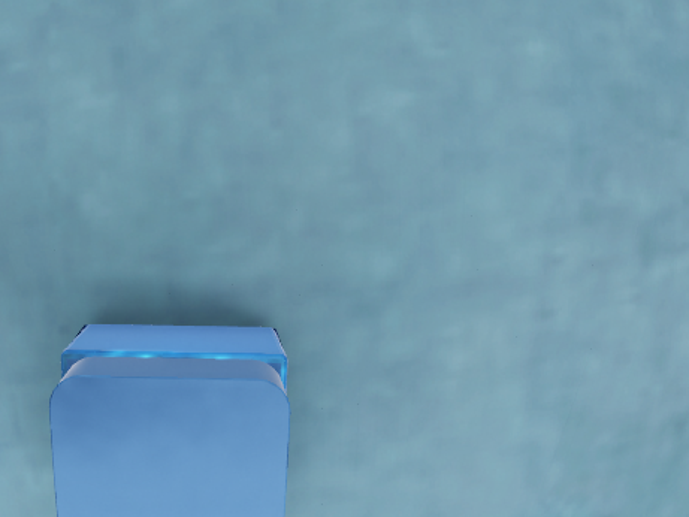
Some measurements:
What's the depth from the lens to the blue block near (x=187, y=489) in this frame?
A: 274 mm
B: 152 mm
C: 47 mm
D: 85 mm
B
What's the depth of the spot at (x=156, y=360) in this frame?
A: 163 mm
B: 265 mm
A
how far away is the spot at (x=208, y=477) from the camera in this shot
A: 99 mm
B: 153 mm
B
